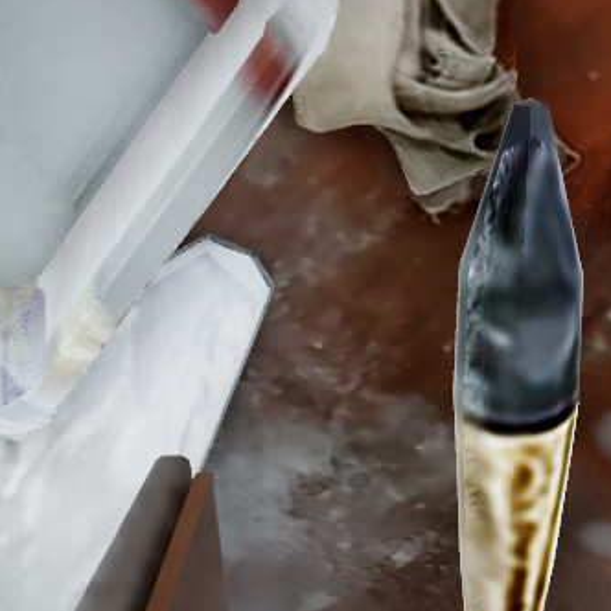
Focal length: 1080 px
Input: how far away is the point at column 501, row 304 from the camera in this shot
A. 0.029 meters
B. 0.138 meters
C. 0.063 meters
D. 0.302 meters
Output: B.
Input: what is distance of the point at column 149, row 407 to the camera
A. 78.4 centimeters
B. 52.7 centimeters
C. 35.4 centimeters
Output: C.
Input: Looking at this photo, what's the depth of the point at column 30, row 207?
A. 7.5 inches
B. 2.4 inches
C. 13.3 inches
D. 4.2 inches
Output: C.
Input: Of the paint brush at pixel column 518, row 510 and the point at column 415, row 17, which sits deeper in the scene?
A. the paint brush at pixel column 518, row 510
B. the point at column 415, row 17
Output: B.
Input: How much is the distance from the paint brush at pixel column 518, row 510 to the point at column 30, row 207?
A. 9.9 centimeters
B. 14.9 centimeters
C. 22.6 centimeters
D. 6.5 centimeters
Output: C.
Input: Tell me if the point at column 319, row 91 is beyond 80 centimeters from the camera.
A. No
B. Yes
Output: A.
